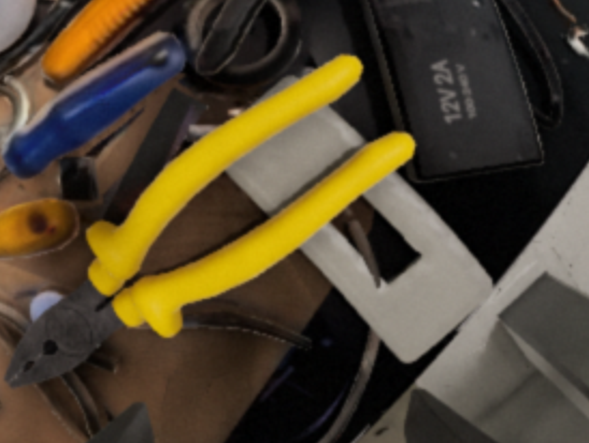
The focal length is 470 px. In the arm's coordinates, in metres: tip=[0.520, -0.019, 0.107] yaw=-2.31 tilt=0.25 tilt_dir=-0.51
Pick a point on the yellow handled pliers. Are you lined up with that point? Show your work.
Yellow handled pliers: at (166, 291)
Spot straight below the gripper: (288, 296)
Error right in the picture ≈ -0.048 m
Error up in the picture ≈ 0.010 m
Picture right, in the arm's axes = (cos(yaw), sin(yaw)) = (cos(-2.31), sin(-2.31)) = (-0.674, -0.739)
Picture up, in the arm's axes = (-sin(yaw), cos(yaw)) = (0.739, -0.674)
Move = error right * picture right + error up * picture up = -0.048 * (-0.674, -0.739) + 0.010 * (0.739, -0.674) = (0.040, 0.029) m
New position = tip + move = (0.520, -0.019) + (0.040, 0.029) = (0.560, 0.010) m
Distance to move = sqrt(0.040^2 + 0.029^2) = 0.049 m
Lined up (within 0.02 m)? 0.049 >= 0.02, so no
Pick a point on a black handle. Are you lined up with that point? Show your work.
Black handle: at (222, 37)
Spot straight below the gripper: (288, 296)
Error right in the picture ≈ -0.025 m
Error up in the picture ≈ 0.110 m
Picture right, in the arm's axes = (cos(yaw), sin(yaw)) = (cos(-2.31), sin(-2.31)) = (-0.674, -0.739)
Picture up, in the arm's axes = (-sin(yaw), cos(yaw)) = (0.739, -0.674)
Move = error right * picture right + error up * picture up = -0.025 * (-0.674, -0.739) + 0.110 * (0.739, -0.674) = (0.098, -0.056) m
New position = tip + move = (0.520, -0.019) + (0.098, -0.056) = (0.618, -0.075) m
Distance to move = sqrt(0.098^2 + (-0.056)^2) = 0.113 m
Lined up (within 0.02 m)? 0.113 >= 0.02, so no
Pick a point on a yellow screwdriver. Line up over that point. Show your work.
Yellow screwdriver: at (31, 226)
Spot straight below the gripper: (288, 296)
Error right in the picture ≈ -0.112 m
Error up in the picture ≈ 0.038 m
Picture right, in the arm's axes = (cos(yaw), sin(yaw)) = (cos(-2.31), sin(-2.31)) = (-0.674, -0.739)
Picture up, in the arm's axes = (-sin(yaw), cos(yaw)) = (0.739, -0.674)
Move = error right * picture right + error up * picture up = -0.112 * (-0.674, -0.739) + 0.038 * (0.739, -0.674) = (0.104, 0.057) m
New position = tip + move = (0.520, -0.019) + (0.104, 0.057) = (0.624, 0.038) m
Distance to move = sqrt(0.104^2 + 0.057^2) = 0.119 m
Lined up already (within 0.02 m)? 0.119 >= 0.02, so no
